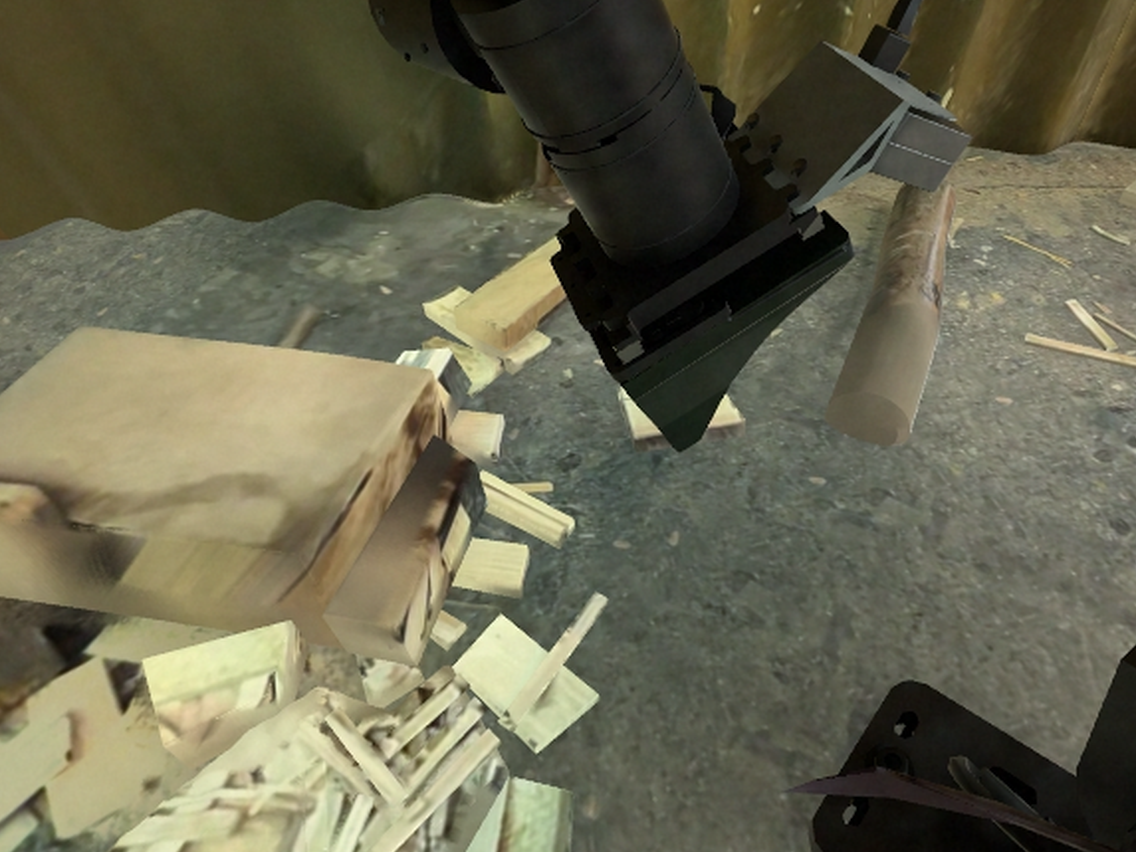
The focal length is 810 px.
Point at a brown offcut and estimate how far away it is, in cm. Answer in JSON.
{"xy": [409, 583], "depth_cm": 29.6}
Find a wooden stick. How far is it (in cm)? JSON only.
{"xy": [897, 347], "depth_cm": 38.2}
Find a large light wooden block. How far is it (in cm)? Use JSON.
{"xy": [125, 440], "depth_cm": 31.6}
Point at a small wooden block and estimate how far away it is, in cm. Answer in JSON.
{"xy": [1135, 195], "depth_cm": 49.9}
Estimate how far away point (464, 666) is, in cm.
31.0
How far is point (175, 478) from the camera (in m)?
0.300
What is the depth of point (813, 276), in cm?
29.9
